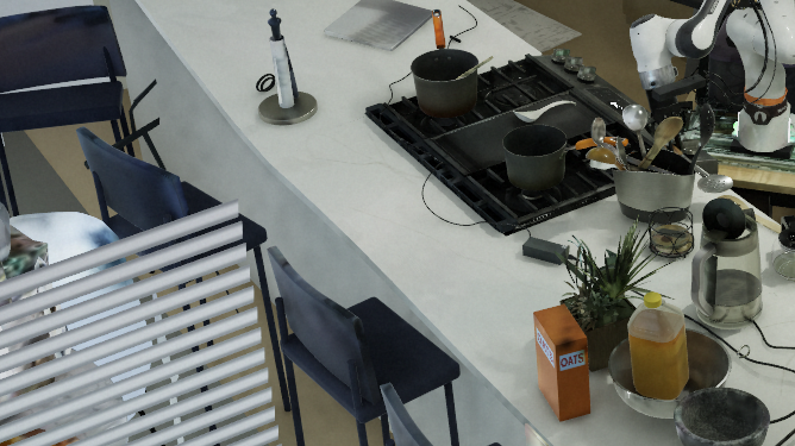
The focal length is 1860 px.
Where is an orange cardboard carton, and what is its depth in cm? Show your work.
Pixel: (567, 335)
Edges: (558, 305), (567, 419)
Apparent size = sqrt((567 - 558)^2 + (419 - 305)^2) = 114 px
Physical size ≈ 25.5 cm
Distance = focal length * physical size / apparent size = 1860 * 25.5 / 114 = 416.1 cm
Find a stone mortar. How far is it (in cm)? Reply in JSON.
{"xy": [721, 425], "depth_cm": 400.0}
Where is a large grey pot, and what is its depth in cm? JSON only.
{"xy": [437, 104], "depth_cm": 517.7}
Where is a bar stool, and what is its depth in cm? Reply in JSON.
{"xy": [373, 344], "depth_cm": 486.3}
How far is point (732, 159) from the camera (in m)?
5.303
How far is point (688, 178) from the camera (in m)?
4.671
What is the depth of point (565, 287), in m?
4.564
